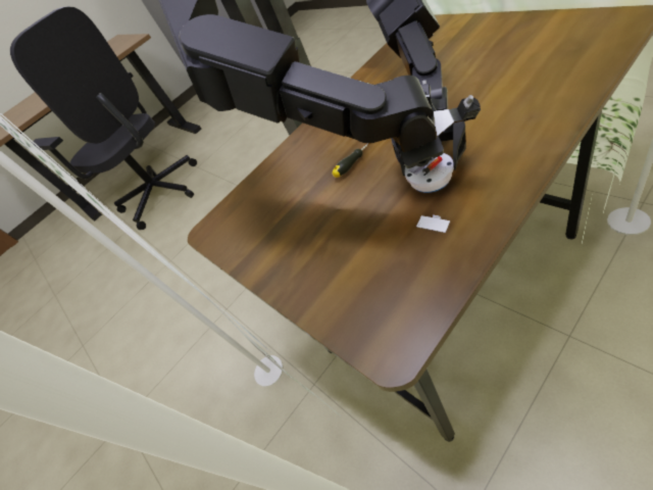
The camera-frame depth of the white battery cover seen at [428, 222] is 0.673 metres.
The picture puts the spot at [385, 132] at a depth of 0.551 metres.
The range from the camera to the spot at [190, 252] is 2.101 metres.
